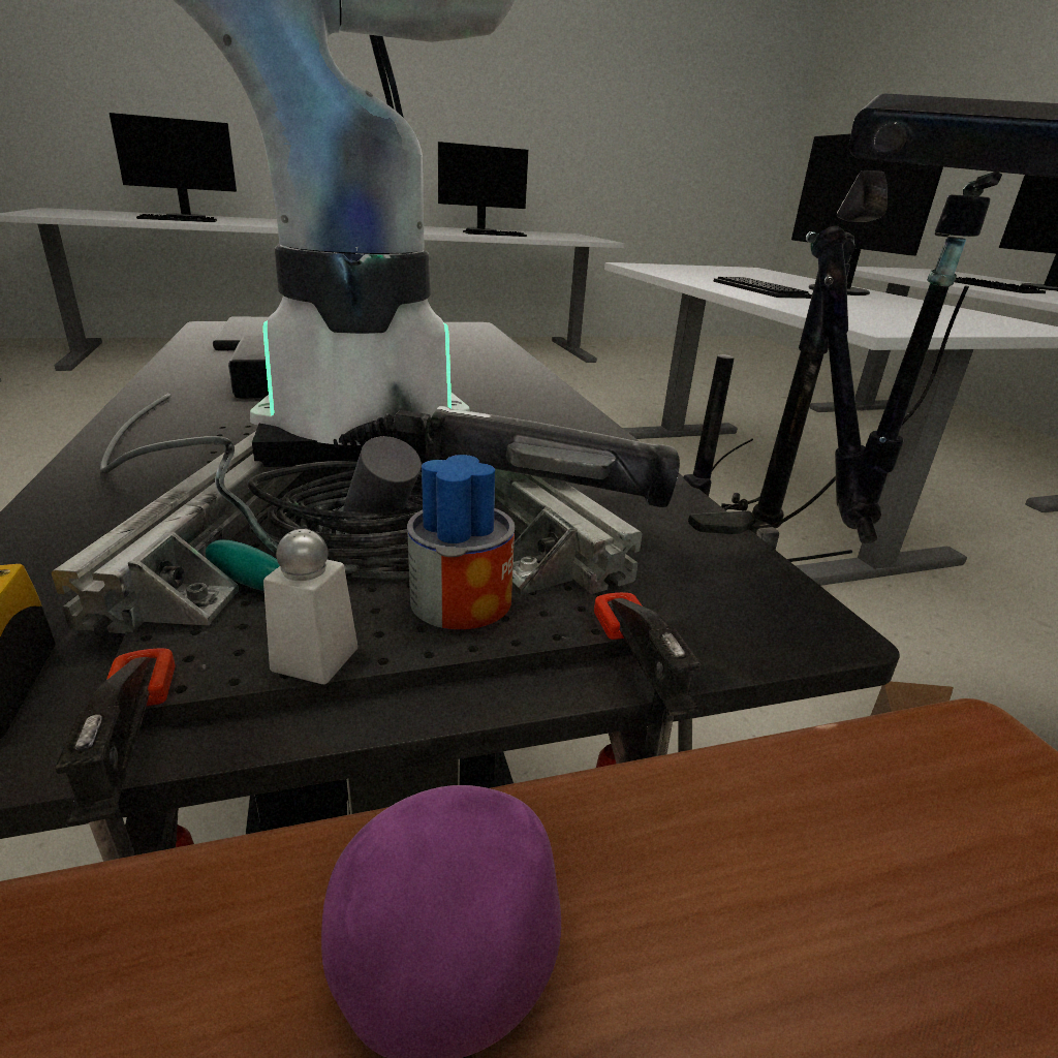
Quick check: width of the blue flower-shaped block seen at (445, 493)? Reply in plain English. Looks like 1.7 inches.
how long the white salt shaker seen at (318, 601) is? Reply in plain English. Estimated 3.2 inches.
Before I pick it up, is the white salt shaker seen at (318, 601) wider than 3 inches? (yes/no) no
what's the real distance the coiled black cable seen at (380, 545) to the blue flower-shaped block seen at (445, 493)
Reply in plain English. It comes to 3.6 inches.
